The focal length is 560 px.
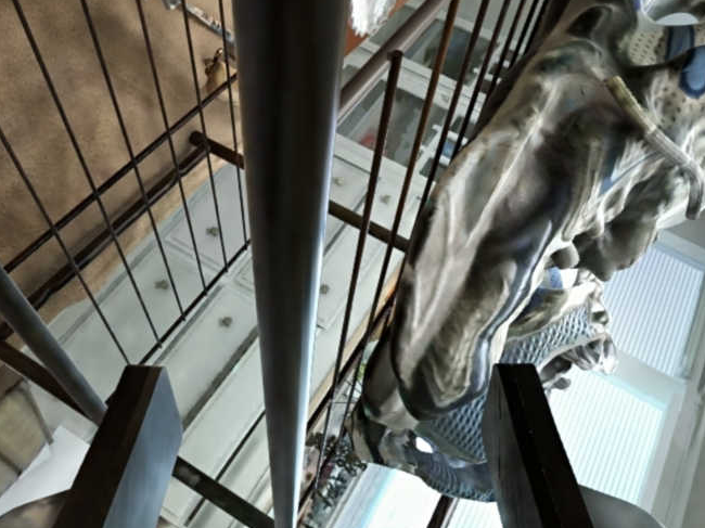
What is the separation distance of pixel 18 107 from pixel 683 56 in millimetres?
413

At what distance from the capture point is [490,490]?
1.092ft

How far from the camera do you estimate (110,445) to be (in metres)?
0.09

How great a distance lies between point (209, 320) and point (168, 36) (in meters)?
1.40

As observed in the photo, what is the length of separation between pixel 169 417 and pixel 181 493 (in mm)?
1526

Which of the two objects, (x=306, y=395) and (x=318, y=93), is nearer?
(x=318, y=93)

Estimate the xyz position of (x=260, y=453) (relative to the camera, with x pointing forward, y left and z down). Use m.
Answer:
(1.629, 0.265, 0.551)

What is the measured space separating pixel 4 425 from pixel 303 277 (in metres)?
1.21

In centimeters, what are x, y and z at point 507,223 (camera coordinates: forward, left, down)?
(18.7, -5.2, -1.3)

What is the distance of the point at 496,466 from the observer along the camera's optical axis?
100 millimetres

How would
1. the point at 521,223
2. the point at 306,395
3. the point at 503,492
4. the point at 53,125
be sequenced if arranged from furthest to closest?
the point at 53,125
the point at 521,223
the point at 306,395
the point at 503,492

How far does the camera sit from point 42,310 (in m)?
0.53

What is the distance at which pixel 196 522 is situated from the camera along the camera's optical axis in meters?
1.53

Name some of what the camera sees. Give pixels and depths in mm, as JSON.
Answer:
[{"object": "dark shoe rack", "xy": [300, 10], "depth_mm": 61}]

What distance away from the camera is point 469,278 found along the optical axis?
187 mm

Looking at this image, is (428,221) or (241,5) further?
(428,221)

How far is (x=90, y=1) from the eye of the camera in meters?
0.40

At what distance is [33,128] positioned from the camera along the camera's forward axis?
423mm
